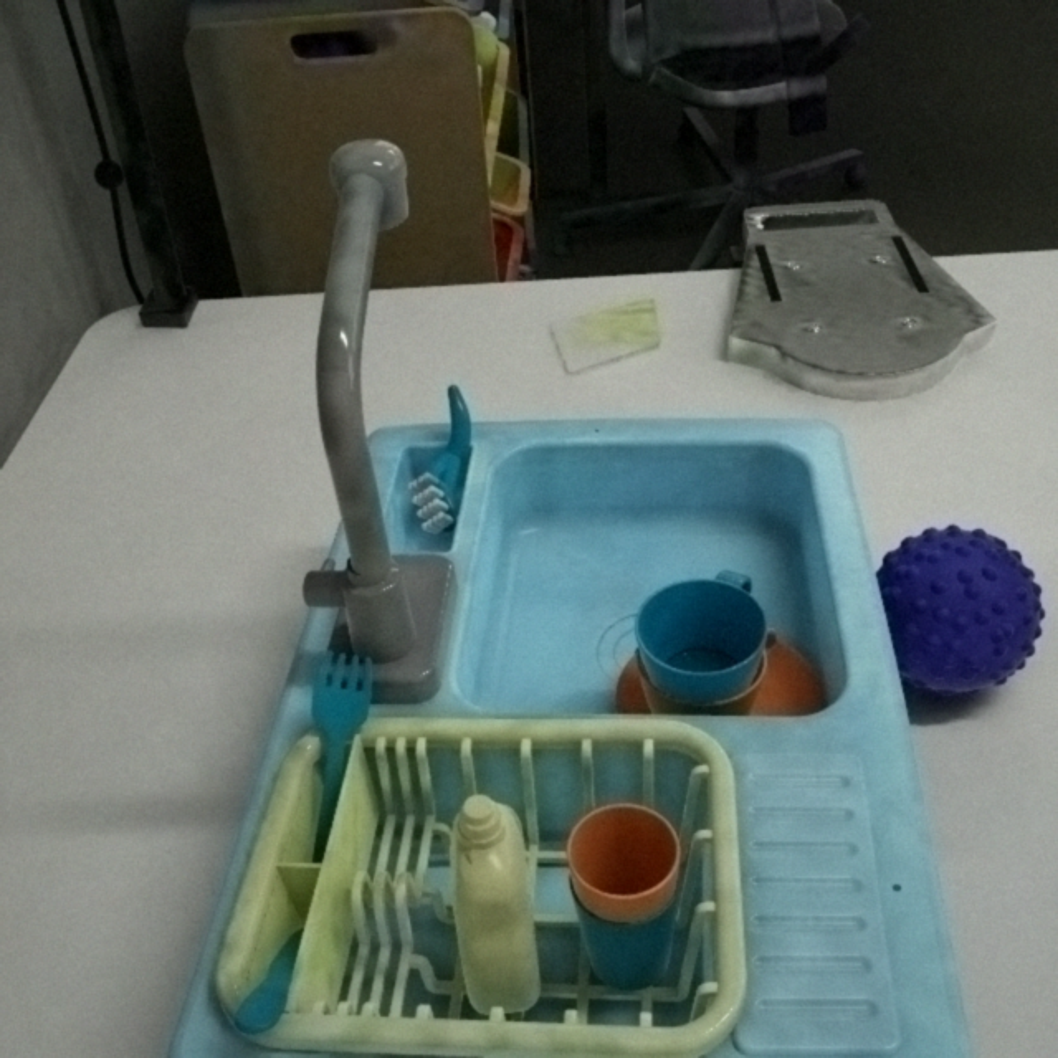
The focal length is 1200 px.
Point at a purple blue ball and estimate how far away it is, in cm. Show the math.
Position in the image: (931, 600)
Endpoints: (945, 527), (982, 687)
Size in pixels = √((982 − 945)² + (687 − 527)²) = 164 px
Actual size ≈ 8.2 cm
Depth = focal length × actual size ÷ size in pixels = 1200 × 8.2 ÷ 164 = 60.0 cm
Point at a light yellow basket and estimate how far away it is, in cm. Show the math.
Position in the image: (326, 908)
Endpoints: (241, 886), (740, 889)
Size in pixels = √((740 − 241)² + (889 − 886)²) = 499 px
Actual size ≈ 18.1 cm
Depth = focal length × actual size ÷ size in pixels = 1200 × 18.1 ÷ 499 = 43.5 cm
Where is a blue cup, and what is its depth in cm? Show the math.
Position in the image: (698, 638)
Endpoints: (641, 655), (766, 624)
Size in pixels = √((766 − 641)² + (655 − 624)²) = 129 px
Actual size ≈ 5.8 cm
Depth = focal length × actual size ÷ size in pixels = 1200 × 5.8 ÷ 129 = 54.0 cm
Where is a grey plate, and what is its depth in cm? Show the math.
Position in the image: (860, 283)
Endpoints: (735, 298), (979, 302)
Size in pixels = √((979 − 735)² + (302 − 298)²) = 244 px
Actual size ≈ 17.9 cm
Depth = focal length × actual size ÷ size in pixels = 1200 × 17.9 ÷ 244 = 88.0 cm
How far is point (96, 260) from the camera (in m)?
1.037
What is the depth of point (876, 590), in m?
0.554
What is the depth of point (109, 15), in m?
0.857
